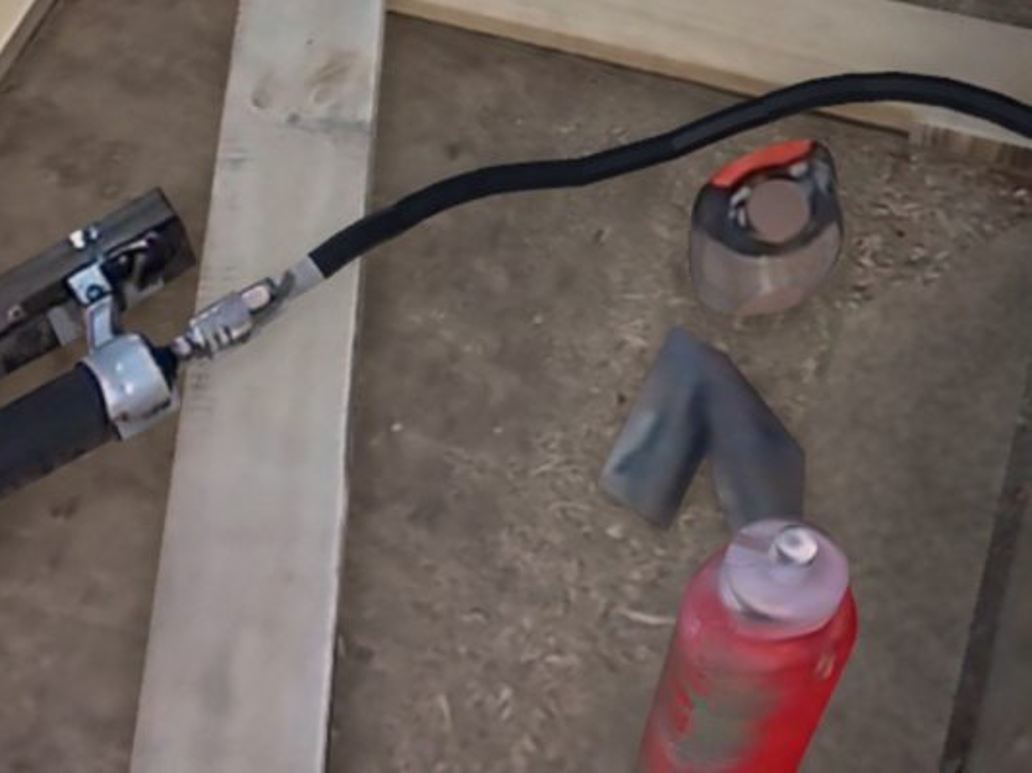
width check, the tape measure vs 120 millimeters: is it wider
(yes/no)
no
Is the red bottle seen at (763, 663) nearer the camera than the tape measure, or is it the reverse? Tell me briefly.
The closer one is the red bottle.
